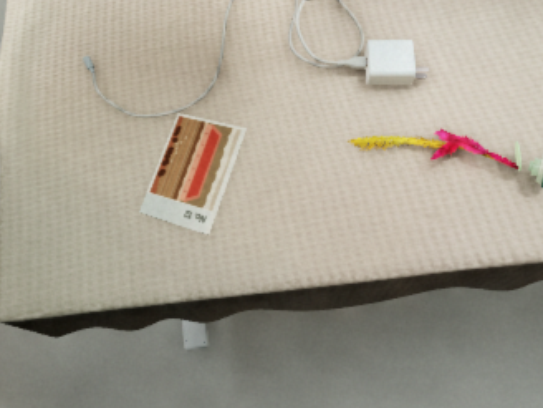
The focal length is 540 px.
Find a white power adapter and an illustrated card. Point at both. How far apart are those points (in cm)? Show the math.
White power adapter: at (389, 70), depth ~ 61.9 cm
Illustrated card: at (209, 165), depth ~ 62.3 cm
Offset across the image ~ 23.3 cm
Depth offset = 62.3 - 61.9 = 0.4 cm
Distance = sqrt(offset across the image**2 + depth offset**2) = sqrt(23.3**2 + 0.4**2) = 23.3 cm
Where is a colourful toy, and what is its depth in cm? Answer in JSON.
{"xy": [456, 143], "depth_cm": 58.4}
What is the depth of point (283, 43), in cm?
68.6
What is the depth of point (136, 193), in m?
0.621
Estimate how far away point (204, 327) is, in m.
1.241
